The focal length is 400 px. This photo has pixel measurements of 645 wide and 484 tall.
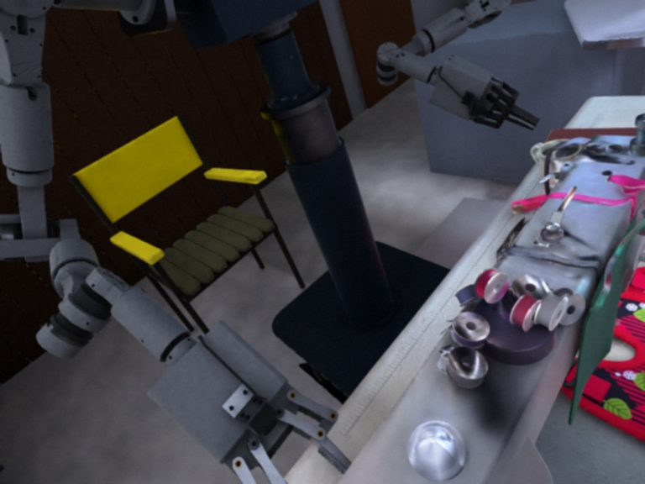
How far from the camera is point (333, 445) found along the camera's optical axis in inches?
14.82

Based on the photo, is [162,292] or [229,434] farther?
[162,292]

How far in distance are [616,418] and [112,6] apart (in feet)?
2.68

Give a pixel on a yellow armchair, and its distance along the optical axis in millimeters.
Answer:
(178, 268), 1510 millimeters

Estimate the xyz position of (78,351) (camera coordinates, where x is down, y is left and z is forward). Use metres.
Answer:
(0.118, 0.263, 0.429)

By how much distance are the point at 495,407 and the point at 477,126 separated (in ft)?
6.28

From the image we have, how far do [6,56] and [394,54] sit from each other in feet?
2.20

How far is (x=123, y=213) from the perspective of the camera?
1.53m

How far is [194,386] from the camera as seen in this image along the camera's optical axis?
1.240 feet

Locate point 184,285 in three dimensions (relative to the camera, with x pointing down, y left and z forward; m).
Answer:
(0.153, 0.489, 1.408)

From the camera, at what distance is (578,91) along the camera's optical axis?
1.52 m

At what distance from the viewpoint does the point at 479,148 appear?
6.434ft

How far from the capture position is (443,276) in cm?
128.0

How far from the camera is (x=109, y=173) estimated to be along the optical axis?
1464mm

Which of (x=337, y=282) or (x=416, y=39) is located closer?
(x=416, y=39)

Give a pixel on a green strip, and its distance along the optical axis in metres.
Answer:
(602,320), 0.299 metres

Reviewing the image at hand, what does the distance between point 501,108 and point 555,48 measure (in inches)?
38.71

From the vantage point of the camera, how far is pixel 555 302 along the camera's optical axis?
0.703ft

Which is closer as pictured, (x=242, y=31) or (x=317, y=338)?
(x=242, y=31)
